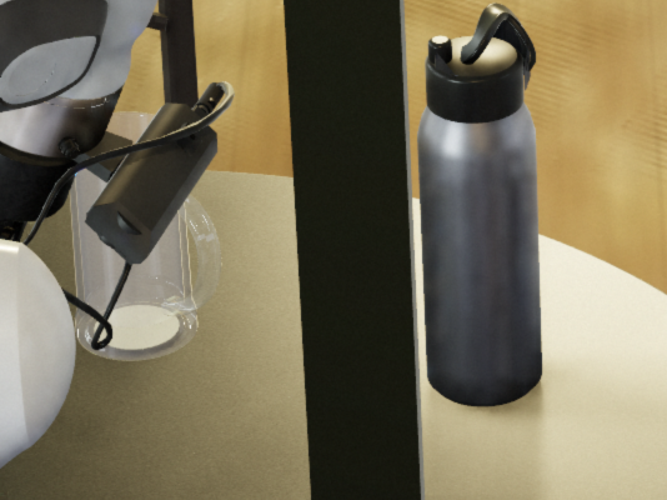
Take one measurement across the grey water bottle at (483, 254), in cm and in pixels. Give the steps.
Real span: about 8.0 cm
Edge pixels: (422, 257), (539, 252)
Apparent span = sqrt((539 - 422)^2 + (257 - 252)^2) = 117 px
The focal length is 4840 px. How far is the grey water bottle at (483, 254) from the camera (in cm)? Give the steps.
Distance from the camera = focal length * real span / apparent span = 4840 * 8.0 / 117 = 330.9 cm
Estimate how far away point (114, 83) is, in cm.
283.4
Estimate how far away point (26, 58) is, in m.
2.72
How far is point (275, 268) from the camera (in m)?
3.49
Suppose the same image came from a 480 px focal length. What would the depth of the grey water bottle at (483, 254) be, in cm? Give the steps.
Distance from the camera = focal length * real span / apparent span = 480 * 8.0 / 117 = 32.8 cm
